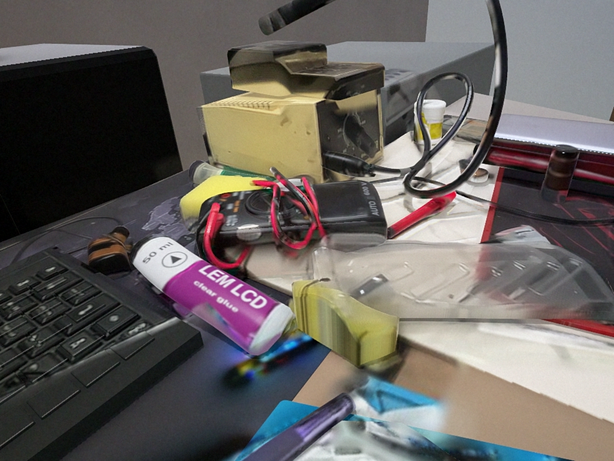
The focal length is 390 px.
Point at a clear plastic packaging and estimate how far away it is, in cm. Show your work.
Pixel: (432, 268)
Edges: (313, 269), (604, 273)
Size in pixels = sqrt((604 - 313)^2 + (273 - 269)^2) = 291 px
True size ≈ 16.2 cm
Depth = focal length * true size / size in pixels = 390 * 16.2 / 291 = 21.7 cm
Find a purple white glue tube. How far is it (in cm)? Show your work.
Pixel: (205, 291)
Edges: (195, 314), (221, 270)
Size in pixels = sqrt((221 - 195)^2 + (314 - 270)^2) = 51 px
True size ≈ 2.9 cm
Depth = focal length * true size / size in pixels = 390 * 2.9 / 51 = 22.2 cm
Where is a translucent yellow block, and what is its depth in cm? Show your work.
Pixel: (351, 320)
Edges: (293, 301), (395, 349)
Size in pixels = sqrt((395 - 293)^2 + (349 - 301)^2) = 113 px
True size ≈ 5.6 cm
Depth = focal length * true size / size in pixels = 390 * 5.6 / 113 = 19.3 cm
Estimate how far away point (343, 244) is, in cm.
24.7
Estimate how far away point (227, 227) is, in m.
0.248
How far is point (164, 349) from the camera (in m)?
0.194
